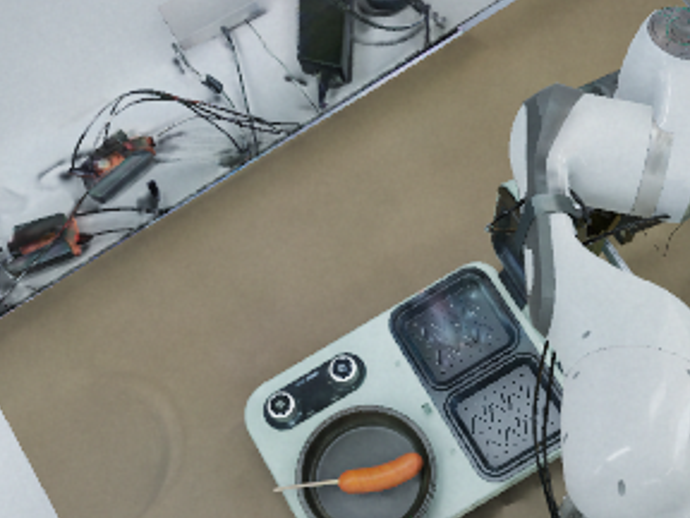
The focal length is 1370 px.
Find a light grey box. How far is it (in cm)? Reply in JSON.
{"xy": [216, 10], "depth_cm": 187.6}
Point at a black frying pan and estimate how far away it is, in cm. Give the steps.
Location: (370, 442)
Endpoints: (302, 509), (433, 496)
Apparent size = √((433 - 302)² + (509 - 496)²) = 132 px
Real size ≈ 15.2 cm
Depth = focal length × real size / apparent size = 1370 × 15.2 / 132 = 157.8 cm
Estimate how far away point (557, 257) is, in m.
1.063
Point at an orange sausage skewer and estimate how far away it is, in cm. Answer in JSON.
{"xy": [384, 476], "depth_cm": 157.2}
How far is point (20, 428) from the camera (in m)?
1.733
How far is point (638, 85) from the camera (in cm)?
119.4
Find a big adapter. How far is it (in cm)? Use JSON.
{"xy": [312, 34], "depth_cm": 182.7}
